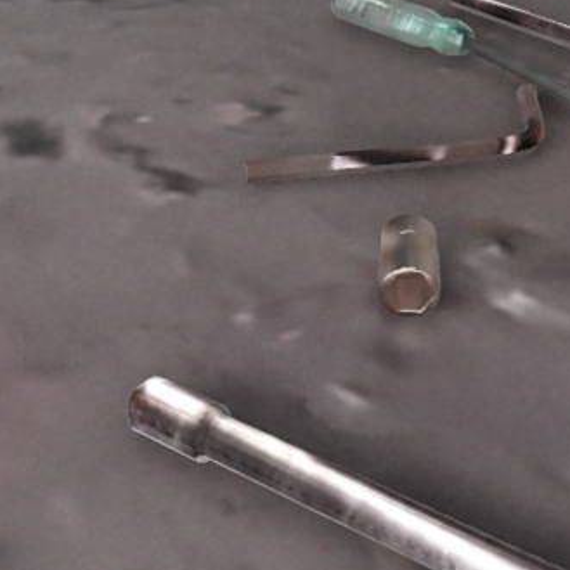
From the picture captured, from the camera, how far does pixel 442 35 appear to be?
0.33 meters

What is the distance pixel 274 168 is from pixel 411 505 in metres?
0.13

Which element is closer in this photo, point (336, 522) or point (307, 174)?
point (336, 522)

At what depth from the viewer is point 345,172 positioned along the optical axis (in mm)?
263

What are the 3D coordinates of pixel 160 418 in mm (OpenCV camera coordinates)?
(-24, 26, 170)

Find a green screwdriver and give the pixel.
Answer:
(350,4)

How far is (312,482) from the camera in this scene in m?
0.16

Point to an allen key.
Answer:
[283,165]

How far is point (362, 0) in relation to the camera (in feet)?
1.16

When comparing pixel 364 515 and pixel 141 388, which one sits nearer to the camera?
pixel 364 515

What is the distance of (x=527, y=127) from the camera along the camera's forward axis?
27.2 cm

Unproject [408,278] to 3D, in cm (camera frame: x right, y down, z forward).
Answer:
(3.1, -0.2, 21.6)

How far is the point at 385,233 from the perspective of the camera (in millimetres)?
217

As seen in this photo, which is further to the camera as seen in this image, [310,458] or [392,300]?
[392,300]

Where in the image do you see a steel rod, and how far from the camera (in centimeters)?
(161,418), 17.0 centimeters

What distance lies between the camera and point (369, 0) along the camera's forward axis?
1.154 ft

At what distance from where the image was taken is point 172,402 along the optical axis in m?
0.17

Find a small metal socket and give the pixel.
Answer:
(406, 265)

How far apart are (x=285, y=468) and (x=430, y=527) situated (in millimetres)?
29

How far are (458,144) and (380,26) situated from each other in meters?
0.11
